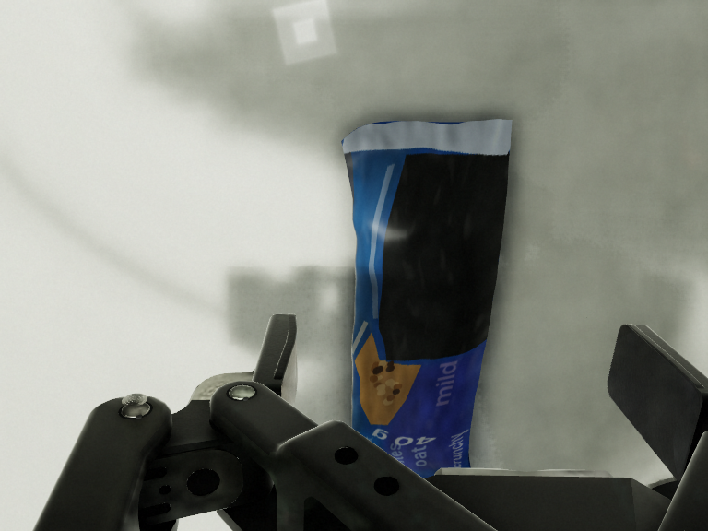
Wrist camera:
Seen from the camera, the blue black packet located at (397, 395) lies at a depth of 204 millimeters.
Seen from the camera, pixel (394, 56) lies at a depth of 180 millimeters.
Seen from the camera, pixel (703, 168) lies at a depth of 193 millimeters.
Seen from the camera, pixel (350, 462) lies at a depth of 85 millimeters.
